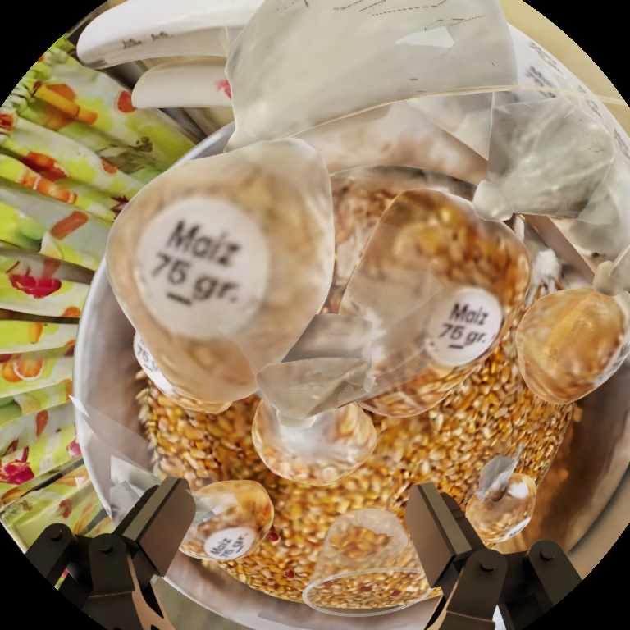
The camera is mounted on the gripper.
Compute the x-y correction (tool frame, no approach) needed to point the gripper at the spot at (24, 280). Left 32.4 centimetres, up 10.3 centimetres.
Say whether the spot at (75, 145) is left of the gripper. Yes.
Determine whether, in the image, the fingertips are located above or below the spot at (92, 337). Below.
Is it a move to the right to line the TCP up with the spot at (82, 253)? No.
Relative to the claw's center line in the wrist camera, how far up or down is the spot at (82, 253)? Up 13.5 centimetres.
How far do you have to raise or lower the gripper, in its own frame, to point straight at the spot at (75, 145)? Up 25.1 centimetres.
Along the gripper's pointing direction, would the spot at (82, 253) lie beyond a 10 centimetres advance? Yes.
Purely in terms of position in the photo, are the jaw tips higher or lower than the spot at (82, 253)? Lower.
